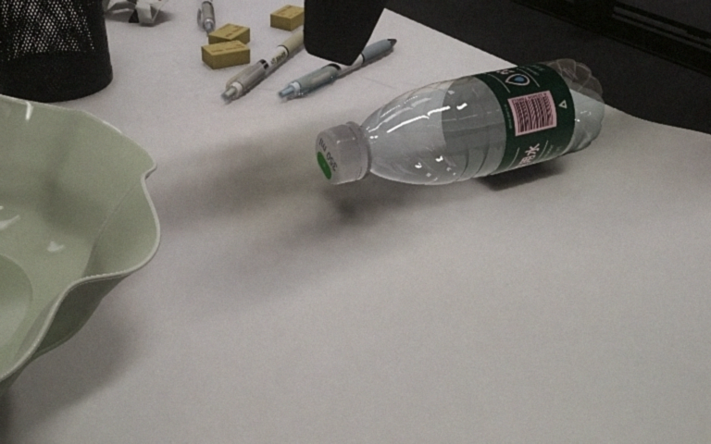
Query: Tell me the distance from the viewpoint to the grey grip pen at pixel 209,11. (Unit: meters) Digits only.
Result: 0.620
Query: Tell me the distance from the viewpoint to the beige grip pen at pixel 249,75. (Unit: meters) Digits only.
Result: 0.513
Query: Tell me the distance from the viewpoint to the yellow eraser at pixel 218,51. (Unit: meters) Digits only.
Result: 0.542
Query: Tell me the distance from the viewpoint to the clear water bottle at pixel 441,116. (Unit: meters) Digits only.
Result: 0.380
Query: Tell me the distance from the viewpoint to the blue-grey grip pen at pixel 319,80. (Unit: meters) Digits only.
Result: 0.524
